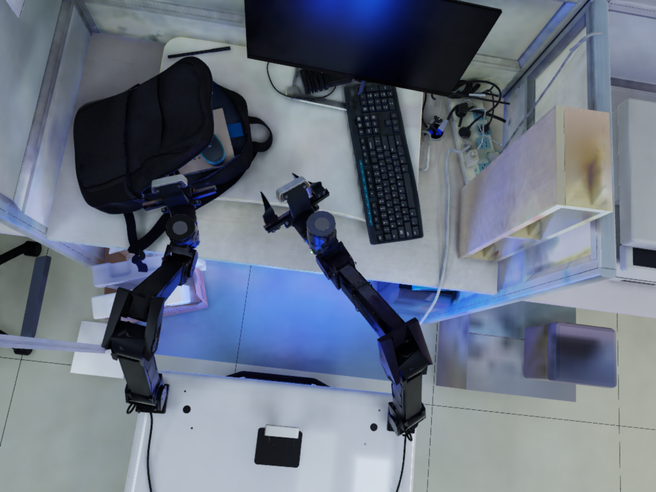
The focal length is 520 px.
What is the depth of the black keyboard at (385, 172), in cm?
144.7
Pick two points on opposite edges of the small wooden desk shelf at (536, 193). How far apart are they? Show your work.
Actual span ~ 22.8 cm
Edge pixels: (514, 141), (555, 236)
Span in pixels = sqrt((555 - 514)**2 + (236 - 141)**2) = 103 px
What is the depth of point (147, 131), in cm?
125.9
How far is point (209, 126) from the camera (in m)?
1.18
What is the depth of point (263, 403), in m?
1.29
